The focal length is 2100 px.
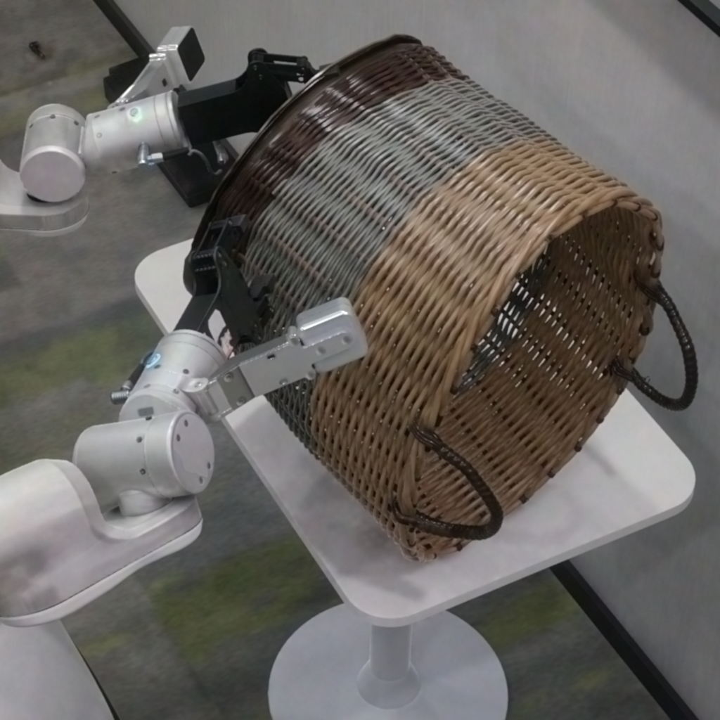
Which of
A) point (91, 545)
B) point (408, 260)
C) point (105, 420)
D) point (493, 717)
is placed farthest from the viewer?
point (105, 420)

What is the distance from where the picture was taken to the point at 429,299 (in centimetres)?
171.0

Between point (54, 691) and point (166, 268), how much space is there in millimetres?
500

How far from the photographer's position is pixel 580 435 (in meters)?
2.034

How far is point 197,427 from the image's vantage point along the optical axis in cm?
149.6

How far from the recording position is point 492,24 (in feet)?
8.023

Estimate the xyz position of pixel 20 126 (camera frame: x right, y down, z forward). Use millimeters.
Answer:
(-553, -379, 3415)

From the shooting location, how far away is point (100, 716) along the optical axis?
7.114ft

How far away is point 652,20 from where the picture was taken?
2143 mm

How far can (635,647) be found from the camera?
2638 millimetres

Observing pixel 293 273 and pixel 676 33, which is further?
pixel 676 33

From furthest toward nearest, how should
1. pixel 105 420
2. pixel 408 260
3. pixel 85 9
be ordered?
pixel 85 9 > pixel 105 420 > pixel 408 260

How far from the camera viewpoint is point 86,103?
11.356 feet

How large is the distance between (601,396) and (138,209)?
1.423 m

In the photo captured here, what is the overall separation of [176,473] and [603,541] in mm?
720

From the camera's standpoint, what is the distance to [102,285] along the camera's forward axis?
123.98 inches

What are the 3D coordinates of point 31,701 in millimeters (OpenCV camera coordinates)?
(-324, 337, 2073)

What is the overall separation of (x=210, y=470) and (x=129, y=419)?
0.075 m

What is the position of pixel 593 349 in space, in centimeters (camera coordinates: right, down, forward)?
(22.1, -1.0, 198.8)

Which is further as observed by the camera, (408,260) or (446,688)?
(446,688)

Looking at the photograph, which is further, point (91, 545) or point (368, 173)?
point (368, 173)

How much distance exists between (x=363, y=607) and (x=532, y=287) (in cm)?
34.7

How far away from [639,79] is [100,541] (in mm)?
990
